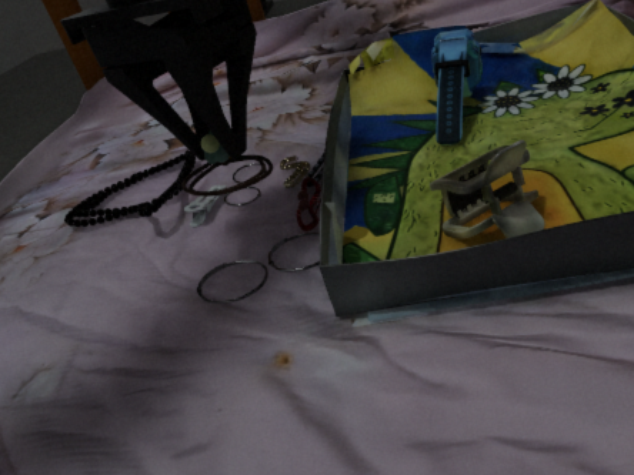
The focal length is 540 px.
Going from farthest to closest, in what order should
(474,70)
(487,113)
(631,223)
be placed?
1. (474,70)
2. (487,113)
3. (631,223)

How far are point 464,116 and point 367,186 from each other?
0.13 metres

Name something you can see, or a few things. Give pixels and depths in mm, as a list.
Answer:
- blue watch (466, 63): 443 mm
- dark bead necklace (187, 156): 523 mm
- red cord bracelet (302, 196): 413 mm

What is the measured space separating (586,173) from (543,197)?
0.119 feet

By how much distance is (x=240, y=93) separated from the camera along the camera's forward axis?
1.162 ft

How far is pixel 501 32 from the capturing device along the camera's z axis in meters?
0.54

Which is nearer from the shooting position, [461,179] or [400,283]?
[400,283]

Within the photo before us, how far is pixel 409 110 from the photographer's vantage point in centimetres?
51.7

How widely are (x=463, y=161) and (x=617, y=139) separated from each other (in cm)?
10.5

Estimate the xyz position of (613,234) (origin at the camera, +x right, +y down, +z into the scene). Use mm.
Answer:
(141, -2, 245)

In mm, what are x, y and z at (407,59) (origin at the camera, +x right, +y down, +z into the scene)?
(94, -180, 553)

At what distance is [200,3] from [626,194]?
25.7 cm

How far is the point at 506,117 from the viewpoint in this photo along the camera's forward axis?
1.445 feet

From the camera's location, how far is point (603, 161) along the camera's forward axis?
341 mm

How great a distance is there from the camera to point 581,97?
16.95 inches

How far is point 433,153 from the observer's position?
0.42m

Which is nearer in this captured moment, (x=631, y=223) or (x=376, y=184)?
(x=631, y=223)

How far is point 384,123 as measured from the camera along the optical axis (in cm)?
50.4
